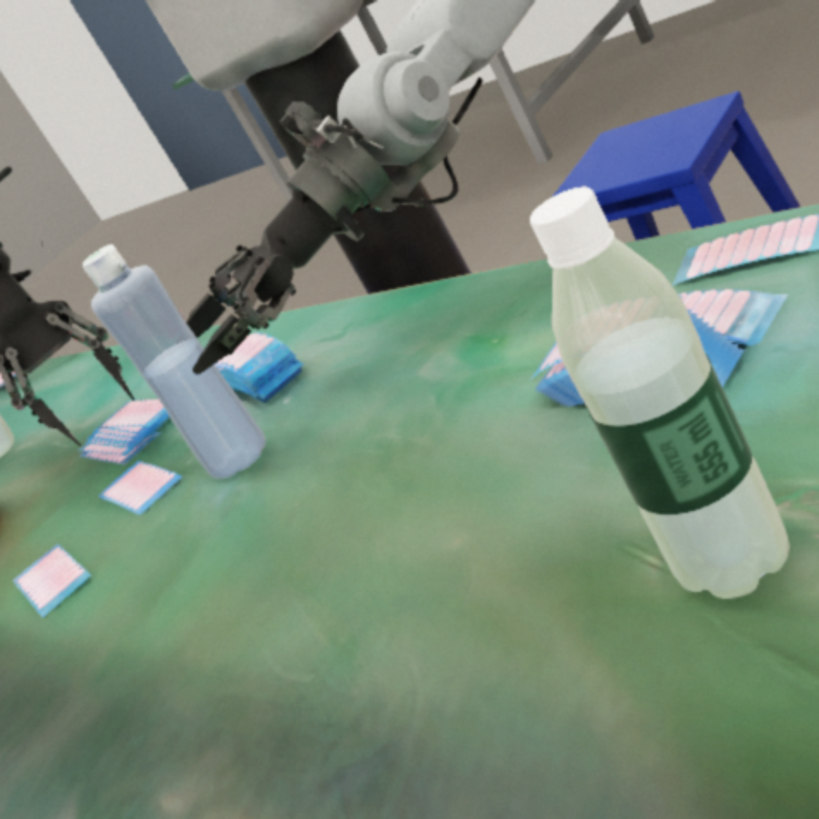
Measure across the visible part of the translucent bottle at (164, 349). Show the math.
True span ≈ 20.5 cm
Edge pixels: (114, 278), (247, 467)
Apparent span = sqrt((247 - 114)^2 + (467 - 278)^2) = 231 px
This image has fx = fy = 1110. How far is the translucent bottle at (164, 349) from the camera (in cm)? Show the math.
Distance = focal length * true span / apparent span = 1110 * 20.5 / 231 = 98.5 cm
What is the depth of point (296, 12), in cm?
119.3
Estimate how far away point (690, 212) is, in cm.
187.7
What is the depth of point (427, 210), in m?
1.371
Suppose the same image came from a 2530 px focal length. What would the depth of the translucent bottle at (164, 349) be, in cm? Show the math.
Distance = focal length * true span / apparent span = 2530 * 20.5 / 231 = 224.5 cm
